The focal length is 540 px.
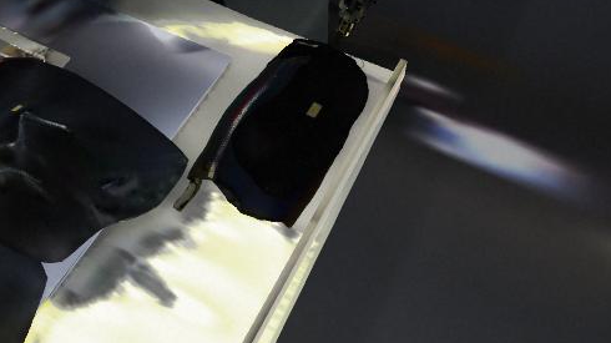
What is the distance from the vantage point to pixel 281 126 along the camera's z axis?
31.18 inches

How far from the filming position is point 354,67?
0.857m

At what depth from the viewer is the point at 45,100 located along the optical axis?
0.769 meters

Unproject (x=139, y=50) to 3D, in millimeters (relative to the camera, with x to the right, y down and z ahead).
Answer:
(-271, -197, 889)

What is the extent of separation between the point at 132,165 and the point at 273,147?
0.195 meters

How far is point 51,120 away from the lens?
2.407 ft

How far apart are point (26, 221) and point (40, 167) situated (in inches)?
2.79

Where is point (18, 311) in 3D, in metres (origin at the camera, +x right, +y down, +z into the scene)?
(-0.358, 0.174, 0.670)

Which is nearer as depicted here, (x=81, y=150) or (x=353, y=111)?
(x=81, y=150)

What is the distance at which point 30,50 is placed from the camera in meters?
0.891

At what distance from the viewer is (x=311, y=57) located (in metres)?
0.859

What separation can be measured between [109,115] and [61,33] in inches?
9.30

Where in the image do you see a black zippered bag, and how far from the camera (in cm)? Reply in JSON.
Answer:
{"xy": [316, 115], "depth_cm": 80.1}

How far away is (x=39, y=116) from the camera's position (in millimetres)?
734

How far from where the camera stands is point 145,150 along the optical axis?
2.482ft

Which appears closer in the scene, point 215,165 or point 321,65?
point 215,165

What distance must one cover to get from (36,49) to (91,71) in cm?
10.8

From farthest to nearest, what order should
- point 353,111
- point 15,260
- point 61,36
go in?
point 61,36, point 353,111, point 15,260
